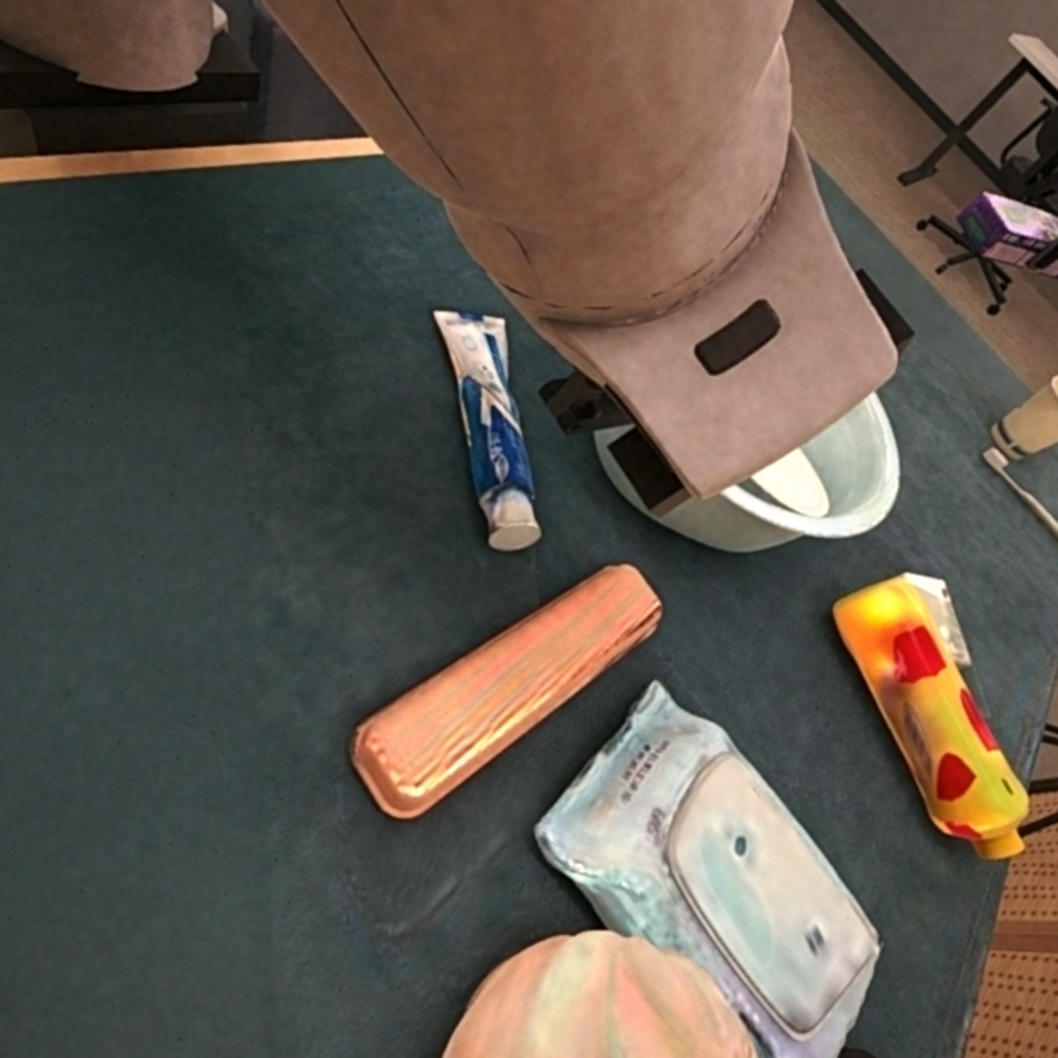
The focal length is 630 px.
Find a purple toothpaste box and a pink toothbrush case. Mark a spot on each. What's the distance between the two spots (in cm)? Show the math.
Purple toothpaste box: at (999, 221), depth ≈ 69.2 cm
Pink toothbrush case: at (387, 755), depth ≈ 28.2 cm
Offset across the image ≈ 71.0 cm
Depth offset = 69.2 − 28.2 = 41.0 cm
Total distance = √(offset across the image² + depth offset²) = √(71.0² + 41.0²) = 82.0 cm
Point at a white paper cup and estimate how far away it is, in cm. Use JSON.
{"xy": [1040, 414], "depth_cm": 74.9}
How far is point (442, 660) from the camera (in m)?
0.343
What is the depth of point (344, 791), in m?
0.293
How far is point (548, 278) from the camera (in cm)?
14.8
